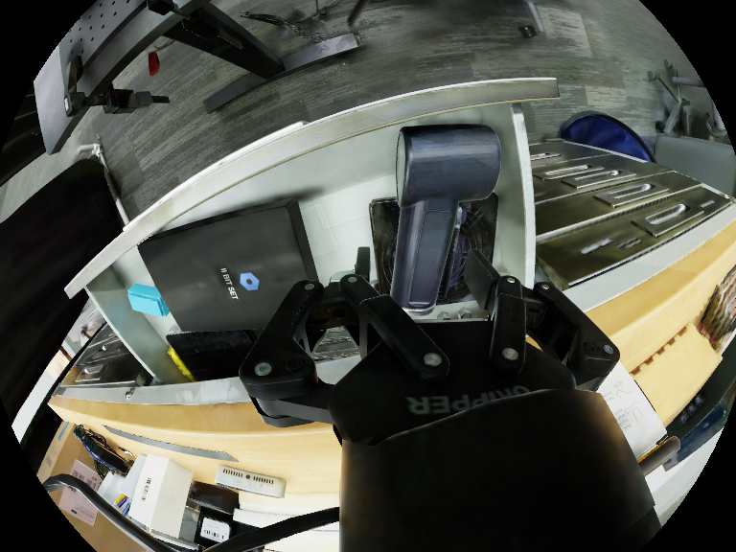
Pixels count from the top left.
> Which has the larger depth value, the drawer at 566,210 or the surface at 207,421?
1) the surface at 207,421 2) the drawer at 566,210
2) the drawer at 566,210
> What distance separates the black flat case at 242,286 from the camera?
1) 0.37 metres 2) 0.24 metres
2) 0.24 metres
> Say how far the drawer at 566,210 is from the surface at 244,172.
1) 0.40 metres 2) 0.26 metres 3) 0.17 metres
1) 0.40 metres
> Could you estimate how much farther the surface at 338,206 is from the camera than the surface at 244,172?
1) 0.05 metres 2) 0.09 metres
2) 0.09 metres
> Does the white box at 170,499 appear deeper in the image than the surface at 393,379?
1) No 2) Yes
2) Yes
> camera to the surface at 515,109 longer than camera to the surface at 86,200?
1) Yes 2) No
2) No
